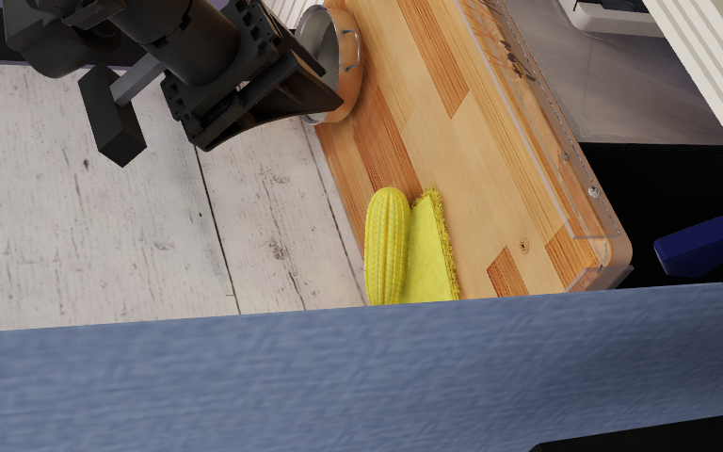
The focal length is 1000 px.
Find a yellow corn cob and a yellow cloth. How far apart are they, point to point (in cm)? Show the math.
Yellow corn cob: at (379, 227), depth ~ 73.5 cm
Yellow cloth: at (436, 272), depth ~ 71.8 cm
Difference in the image plane ~ 5.2 cm
Depth difference = 73.5 - 71.8 = 1.7 cm
Distance = sqrt(difference in the image plane**2 + depth difference**2) = sqrt(5.2**2 + 1.7**2) = 5.5 cm
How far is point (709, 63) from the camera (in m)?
0.490
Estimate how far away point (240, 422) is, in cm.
52.1
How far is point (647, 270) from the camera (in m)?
0.778
